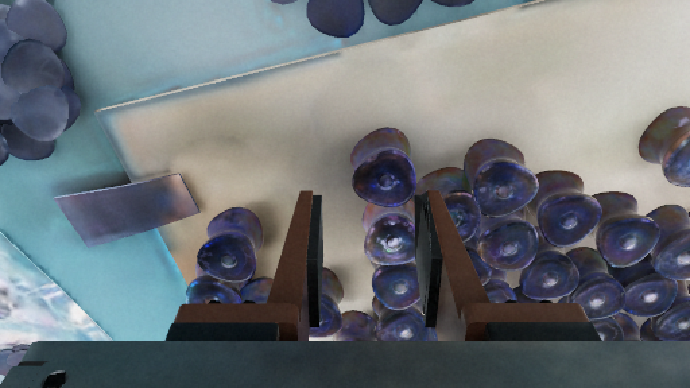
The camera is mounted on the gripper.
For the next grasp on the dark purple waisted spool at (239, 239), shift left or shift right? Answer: left
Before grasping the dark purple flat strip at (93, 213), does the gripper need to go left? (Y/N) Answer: Y
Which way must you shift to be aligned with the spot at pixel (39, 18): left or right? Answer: left
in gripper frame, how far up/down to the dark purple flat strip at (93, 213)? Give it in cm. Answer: down: 1.9 cm
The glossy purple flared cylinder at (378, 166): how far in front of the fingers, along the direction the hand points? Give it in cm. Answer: approximately 1.6 cm
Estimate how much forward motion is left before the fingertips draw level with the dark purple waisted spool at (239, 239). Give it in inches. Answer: approximately 0.6 in
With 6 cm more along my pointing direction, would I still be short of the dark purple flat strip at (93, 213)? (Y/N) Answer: N
